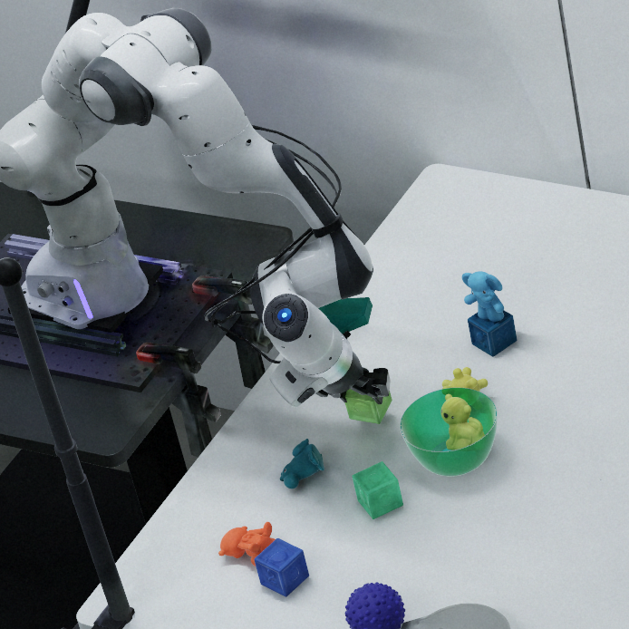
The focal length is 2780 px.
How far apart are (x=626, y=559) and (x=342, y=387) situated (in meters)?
0.51

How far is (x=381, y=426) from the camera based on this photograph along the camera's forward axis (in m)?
4.41

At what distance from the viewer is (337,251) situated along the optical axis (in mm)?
4109

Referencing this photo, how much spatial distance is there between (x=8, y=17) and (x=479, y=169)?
1.00m

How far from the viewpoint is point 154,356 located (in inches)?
174.41

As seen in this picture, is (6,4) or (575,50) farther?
(6,4)

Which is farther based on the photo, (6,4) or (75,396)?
(6,4)

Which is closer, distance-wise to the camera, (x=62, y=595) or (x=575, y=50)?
(x=575, y=50)

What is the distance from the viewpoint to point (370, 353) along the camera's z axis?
4561mm

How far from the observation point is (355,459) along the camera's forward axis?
14.308 feet

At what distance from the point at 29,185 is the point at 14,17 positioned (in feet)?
3.40

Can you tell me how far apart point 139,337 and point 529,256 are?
684mm

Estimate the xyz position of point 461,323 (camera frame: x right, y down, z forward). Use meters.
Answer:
(0.243, 0.014, 4.580)

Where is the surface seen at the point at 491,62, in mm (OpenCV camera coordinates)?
(303, -431, 4740)

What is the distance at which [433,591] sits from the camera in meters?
4.09

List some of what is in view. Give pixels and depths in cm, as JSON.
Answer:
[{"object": "green block", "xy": [378, 500], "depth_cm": 422.9}, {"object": "purple ball", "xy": [375, 612], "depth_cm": 398.1}, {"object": "light blue toy", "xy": [486, 299], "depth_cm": 444.3}, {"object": "blue block", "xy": [277, 568], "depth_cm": 411.5}]

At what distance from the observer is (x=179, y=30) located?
4085mm

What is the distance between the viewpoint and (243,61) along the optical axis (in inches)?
198.44
